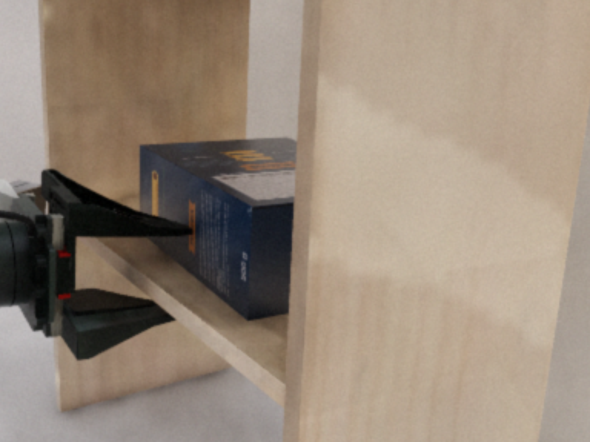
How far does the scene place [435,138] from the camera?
1.243 feet

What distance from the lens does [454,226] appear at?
404 millimetres

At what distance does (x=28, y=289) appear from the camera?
19.52 inches

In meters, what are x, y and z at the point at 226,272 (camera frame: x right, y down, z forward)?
(-0.043, 0.032, 0.482)

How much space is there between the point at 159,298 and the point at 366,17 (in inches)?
10.09

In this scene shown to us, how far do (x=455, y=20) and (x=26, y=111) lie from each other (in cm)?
77.3

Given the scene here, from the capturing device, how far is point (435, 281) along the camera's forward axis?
16.04 inches

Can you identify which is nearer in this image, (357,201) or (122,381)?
(357,201)

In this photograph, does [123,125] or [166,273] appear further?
[123,125]

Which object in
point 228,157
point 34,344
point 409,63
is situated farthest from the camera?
point 34,344

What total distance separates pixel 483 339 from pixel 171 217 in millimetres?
238

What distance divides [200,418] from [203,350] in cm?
9.1

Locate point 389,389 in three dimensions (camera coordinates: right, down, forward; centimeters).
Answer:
(5.0, 9.0, 40.9)

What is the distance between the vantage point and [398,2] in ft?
1.123

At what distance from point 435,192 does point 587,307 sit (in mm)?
284

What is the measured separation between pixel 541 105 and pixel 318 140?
0.153m

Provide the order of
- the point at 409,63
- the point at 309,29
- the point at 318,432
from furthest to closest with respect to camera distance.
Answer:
the point at 318,432 → the point at 409,63 → the point at 309,29

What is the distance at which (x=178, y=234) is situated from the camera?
1.688ft

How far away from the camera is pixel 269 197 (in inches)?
18.31

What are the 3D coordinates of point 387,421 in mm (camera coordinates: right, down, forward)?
(50, 108, 415)

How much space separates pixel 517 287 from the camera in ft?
1.482

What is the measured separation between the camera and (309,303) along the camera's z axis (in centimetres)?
35.9
